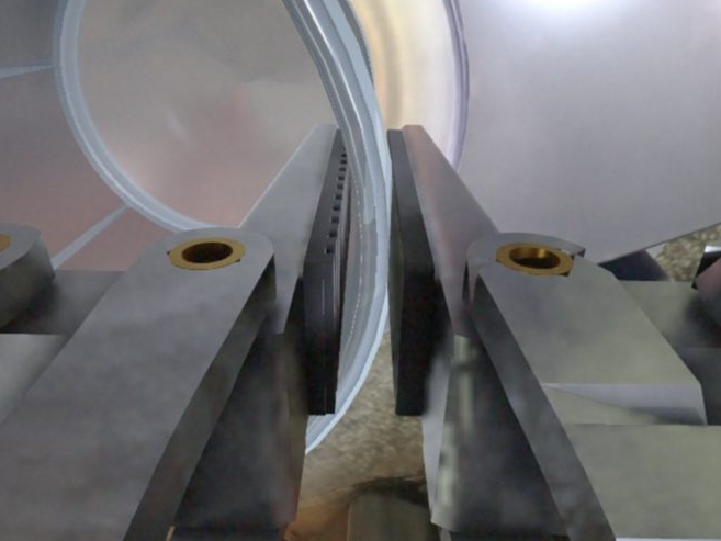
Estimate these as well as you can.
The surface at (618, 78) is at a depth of 25.5 cm.
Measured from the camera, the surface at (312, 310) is 5.5 cm away.
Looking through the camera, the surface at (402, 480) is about 148.3 cm away.
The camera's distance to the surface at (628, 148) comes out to 26.9 cm.
